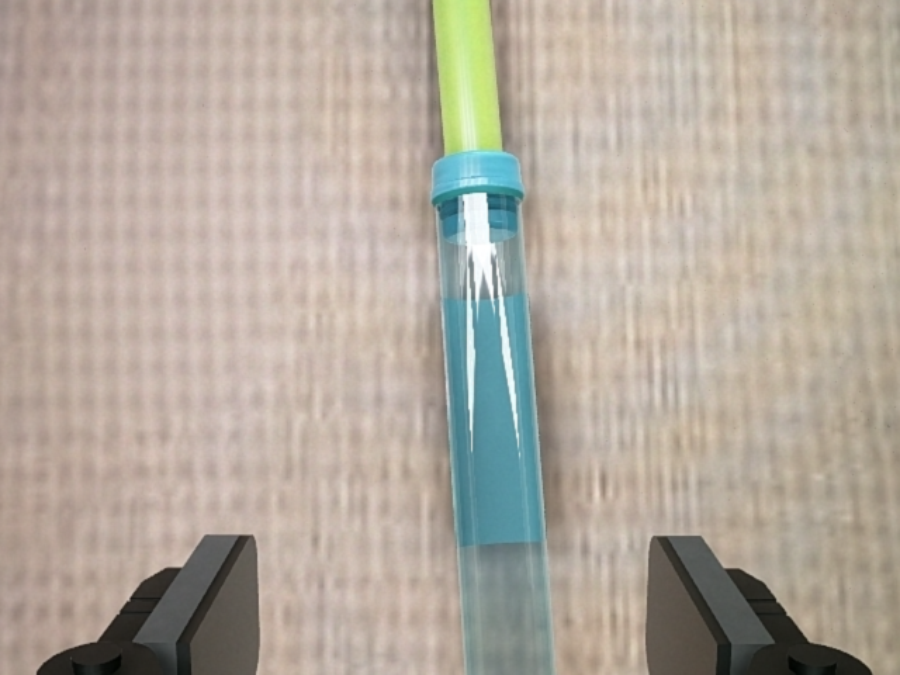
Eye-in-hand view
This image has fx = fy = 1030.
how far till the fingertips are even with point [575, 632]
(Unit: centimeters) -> 16.4 centimeters.
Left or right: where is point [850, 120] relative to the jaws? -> Right.
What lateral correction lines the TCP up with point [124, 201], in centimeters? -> Left 11.1 centimeters.
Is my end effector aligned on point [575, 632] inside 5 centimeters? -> Nope.
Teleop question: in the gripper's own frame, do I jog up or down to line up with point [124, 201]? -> Up.
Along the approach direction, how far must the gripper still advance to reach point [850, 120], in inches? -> 8.4 inches.
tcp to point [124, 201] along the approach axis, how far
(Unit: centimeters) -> 20.9 centimeters.
